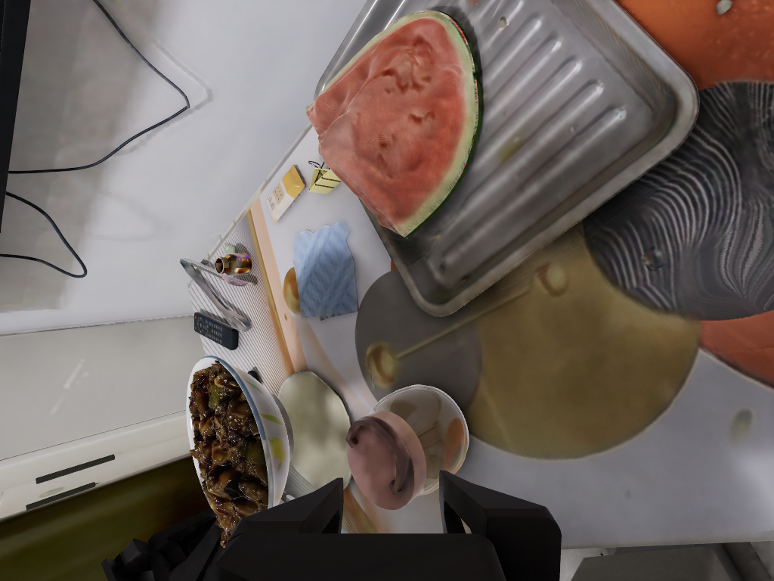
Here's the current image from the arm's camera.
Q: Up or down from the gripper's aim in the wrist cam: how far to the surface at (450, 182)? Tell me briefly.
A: Estimate: 0.176 metres up.
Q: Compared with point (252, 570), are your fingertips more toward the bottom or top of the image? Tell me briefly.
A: The fingertips are closer to the top edge than point (252, 570).
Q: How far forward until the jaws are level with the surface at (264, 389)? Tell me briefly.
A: Still 0.201 metres.
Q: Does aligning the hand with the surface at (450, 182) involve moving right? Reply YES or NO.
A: YES
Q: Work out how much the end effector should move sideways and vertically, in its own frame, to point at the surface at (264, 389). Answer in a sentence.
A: You'd move 0.118 metres left and 0.024 metres down.
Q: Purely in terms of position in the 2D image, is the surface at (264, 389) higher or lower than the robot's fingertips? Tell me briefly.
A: In the 2D image, the surface at (264, 389) appears higher than the robot's fingertips.
